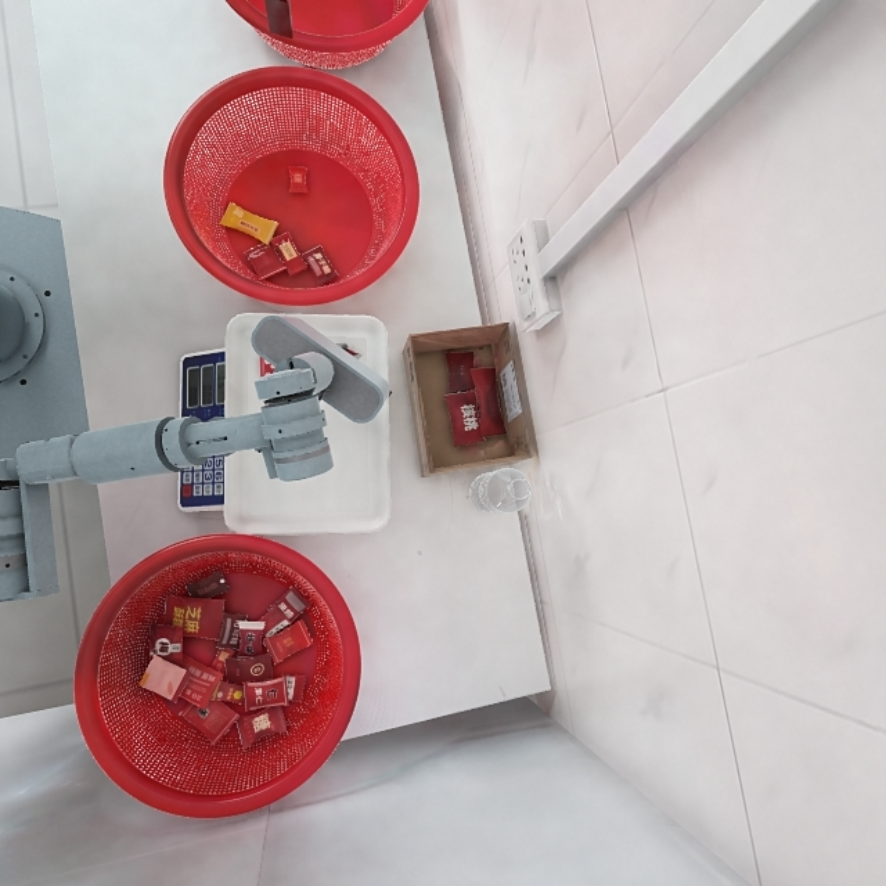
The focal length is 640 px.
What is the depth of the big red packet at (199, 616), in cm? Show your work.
Real size ~ 7.9 cm
Edge pixels: (164, 613), (222, 619)
Apparent size = sqrt((222 - 164)**2 + (619 - 613)**2) = 58 px
Depth = focal length * real size / apparent size = 640 * 7.9 / 58 = 87.2 cm
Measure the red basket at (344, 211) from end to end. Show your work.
Real size ~ 34.8 cm
Edge pixels: (163, 185), (419, 185)
Apparent size = 419 - 163 = 256 px
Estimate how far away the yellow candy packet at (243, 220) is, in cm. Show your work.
Real size ~ 7.6 cm
Edge pixels: (225, 213), (272, 233)
Apparent size = sqrt((272 - 225)**2 + (233 - 213)**2) = 51 px
Depth = focal length * real size / apparent size = 640 * 7.6 / 51 = 95.4 cm
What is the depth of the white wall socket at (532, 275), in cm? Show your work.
Real size ~ 13.1 cm
Edge pixels: (523, 221), (542, 326)
Apparent size = sqrt((542 - 523)**2 + (326 - 221)**2) = 107 px
Depth = focal length * real size / apparent size = 640 * 13.1 / 107 = 78.4 cm
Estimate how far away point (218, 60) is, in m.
1.024
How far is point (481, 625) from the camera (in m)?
0.995
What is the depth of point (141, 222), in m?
0.979
